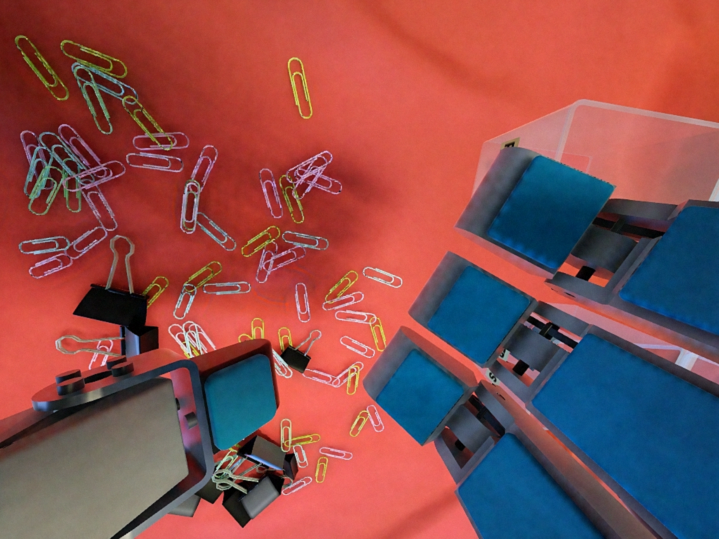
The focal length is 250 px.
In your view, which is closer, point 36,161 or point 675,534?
point 675,534

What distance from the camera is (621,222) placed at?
0.063 m

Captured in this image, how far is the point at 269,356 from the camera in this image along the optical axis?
0.084 metres

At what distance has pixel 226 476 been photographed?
0.183 metres

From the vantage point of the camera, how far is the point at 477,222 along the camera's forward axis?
0.218 ft

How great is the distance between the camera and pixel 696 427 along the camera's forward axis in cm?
4.1

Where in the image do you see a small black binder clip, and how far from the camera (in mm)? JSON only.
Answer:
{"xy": [292, 361], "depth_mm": 163}

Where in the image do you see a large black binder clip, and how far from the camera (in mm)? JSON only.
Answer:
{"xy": [132, 335], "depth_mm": 146}

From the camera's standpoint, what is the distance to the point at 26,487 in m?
0.043

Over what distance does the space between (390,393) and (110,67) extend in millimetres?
189

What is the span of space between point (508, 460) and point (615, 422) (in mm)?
25

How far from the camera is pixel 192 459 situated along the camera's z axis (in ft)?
0.238

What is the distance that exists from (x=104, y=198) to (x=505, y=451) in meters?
0.203

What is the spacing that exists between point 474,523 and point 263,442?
16.4 centimetres

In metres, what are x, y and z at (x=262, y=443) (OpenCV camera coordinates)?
(-0.070, 0.124, 0.179)

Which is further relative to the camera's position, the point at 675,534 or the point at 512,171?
the point at 512,171

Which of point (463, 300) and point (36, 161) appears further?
point (36, 161)

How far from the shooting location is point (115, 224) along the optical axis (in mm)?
136

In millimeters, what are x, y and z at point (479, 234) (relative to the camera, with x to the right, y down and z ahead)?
(32, -9, 66)
